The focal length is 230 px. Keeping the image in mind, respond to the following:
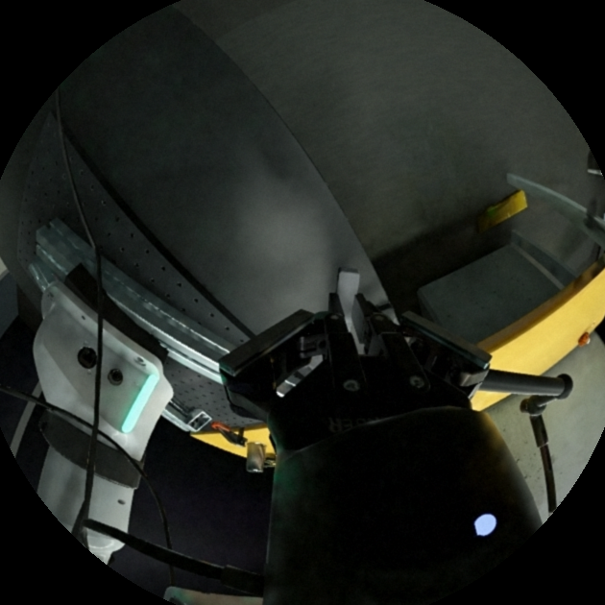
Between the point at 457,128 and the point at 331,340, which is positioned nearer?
the point at 331,340

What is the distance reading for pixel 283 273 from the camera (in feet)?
0.73

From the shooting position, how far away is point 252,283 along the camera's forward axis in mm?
230

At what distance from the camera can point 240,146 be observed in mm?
146

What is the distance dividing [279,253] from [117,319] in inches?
7.20

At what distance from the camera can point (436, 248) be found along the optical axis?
0.98 m

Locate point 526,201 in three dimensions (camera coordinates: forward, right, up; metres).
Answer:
(0.733, 1.288, 0.585)

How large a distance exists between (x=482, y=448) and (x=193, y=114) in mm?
242

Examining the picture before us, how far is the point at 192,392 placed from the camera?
0.36 meters

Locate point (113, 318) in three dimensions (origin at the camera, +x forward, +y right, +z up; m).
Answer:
(0.172, -0.192, -0.016)

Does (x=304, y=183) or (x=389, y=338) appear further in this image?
(x=304, y=183)

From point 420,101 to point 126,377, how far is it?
115.7 cm

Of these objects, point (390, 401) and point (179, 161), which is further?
point (179, 161)

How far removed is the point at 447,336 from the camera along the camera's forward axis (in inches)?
3.95

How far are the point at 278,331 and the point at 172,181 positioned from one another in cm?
17.0

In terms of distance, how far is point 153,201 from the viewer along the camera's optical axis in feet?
0.55

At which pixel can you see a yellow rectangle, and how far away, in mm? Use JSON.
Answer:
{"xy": [502, 208], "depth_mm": 773}

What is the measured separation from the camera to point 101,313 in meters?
0.14
